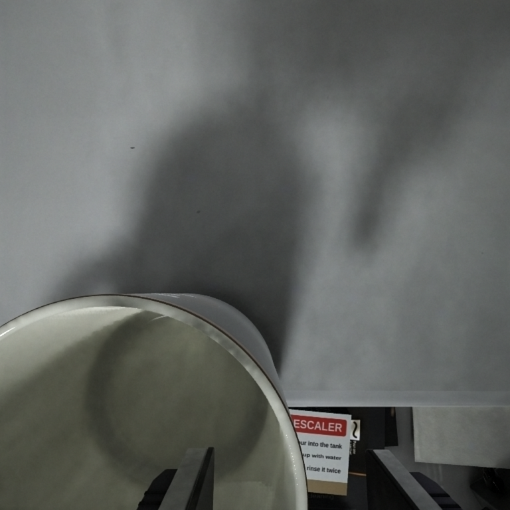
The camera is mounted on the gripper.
Tell me the end-effector-frame translation to the surface at (421, 340). I need it in centimeters. Return JSON. Positive means right and up and forward.

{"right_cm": 7.3, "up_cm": 3.0, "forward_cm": 7.0}

how much to nudge the hand left or right for the surface at (174, 48)
I need it in centimeters. Return JSON. Positive means right.

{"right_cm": -5.3}

What depth would a depth sensor at the camera report for the surface at (174, 48)? I need it in centimeters. Return JSON.

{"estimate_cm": 18.0}

Left of the end effector or right of it, where's the surface at (122, 99)? Return JSON.

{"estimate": "left"}

Estimate depth: the surface at (122, 99). I need it in centimeters. Return JSON.

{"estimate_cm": 17.7}

Should the gripper go up or down in the onboard camera view so it's aimed squarely at the surface at (174, 48)? Return JSON.

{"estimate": "up"}

